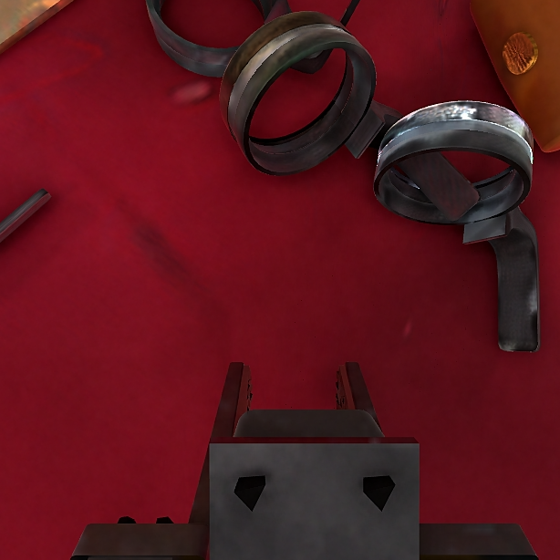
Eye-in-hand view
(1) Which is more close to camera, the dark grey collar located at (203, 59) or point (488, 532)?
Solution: point (488, 532)
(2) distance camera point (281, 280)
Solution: roughly 202 mm
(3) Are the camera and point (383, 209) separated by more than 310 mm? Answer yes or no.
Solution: no
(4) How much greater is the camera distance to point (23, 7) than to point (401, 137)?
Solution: roughly 28 mm
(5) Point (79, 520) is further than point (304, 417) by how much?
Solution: roughly 105 mm
